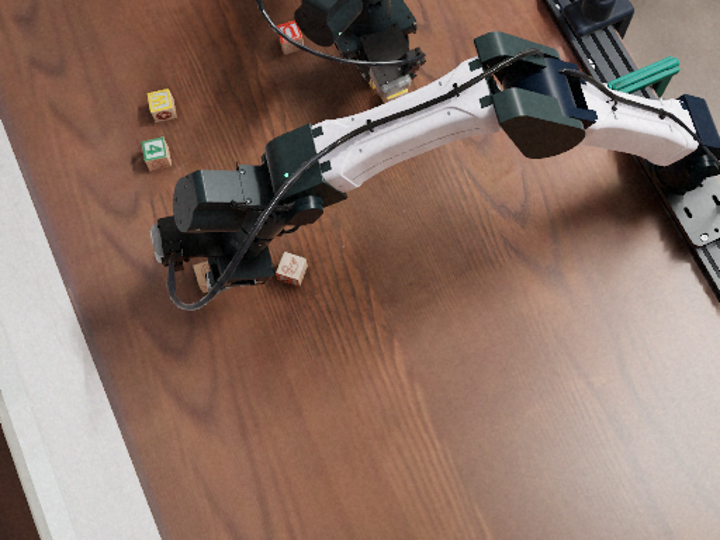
(1) Can you estimate how far the point at (144, 38) is from the block seen at (151, 151) (m)?
Solution: 0.19
(2) Which is nearer to us in this shot, the block seen at (151, 151) or the point at (75, 532)?
Solution: point at (75, 532)
(3) How far does the point at (156, 49) lie from the point of view of this shot (m)?
Solution: 1.36
